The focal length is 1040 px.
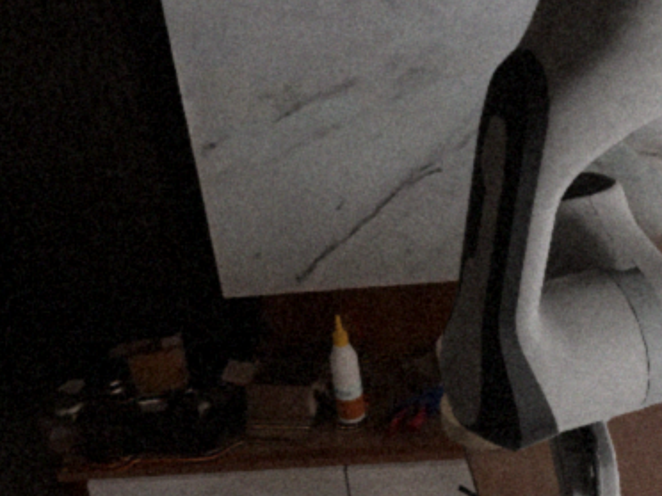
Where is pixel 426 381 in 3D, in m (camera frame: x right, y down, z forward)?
(0.198, 0.277, 2.159)

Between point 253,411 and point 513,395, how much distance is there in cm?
155.3

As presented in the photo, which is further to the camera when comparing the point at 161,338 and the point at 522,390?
the point at 161,338

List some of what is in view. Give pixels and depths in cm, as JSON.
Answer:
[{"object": "small box", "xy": [164, 363], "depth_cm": 225.4}, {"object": "glue bottle", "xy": [342, 365], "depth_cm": 202.8}]

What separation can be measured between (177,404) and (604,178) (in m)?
1.594

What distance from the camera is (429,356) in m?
2.226

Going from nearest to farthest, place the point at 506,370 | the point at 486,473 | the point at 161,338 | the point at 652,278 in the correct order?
the point at 506,370
the point at 652,278
the point at 486,473
the point at 161,338

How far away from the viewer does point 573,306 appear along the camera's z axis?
0.640m

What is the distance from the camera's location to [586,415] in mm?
644

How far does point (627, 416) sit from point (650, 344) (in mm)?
394

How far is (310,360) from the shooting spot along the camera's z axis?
2.143m

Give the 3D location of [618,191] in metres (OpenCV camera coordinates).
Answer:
(0.196, -0.039, 0.709)

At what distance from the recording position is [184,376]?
2.266 metres

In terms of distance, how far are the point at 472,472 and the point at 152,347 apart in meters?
1.388

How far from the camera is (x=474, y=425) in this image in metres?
0.646

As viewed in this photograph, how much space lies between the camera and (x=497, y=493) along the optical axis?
93.2cm

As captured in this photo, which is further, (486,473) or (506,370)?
(486,473)

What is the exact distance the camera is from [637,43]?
0.523m
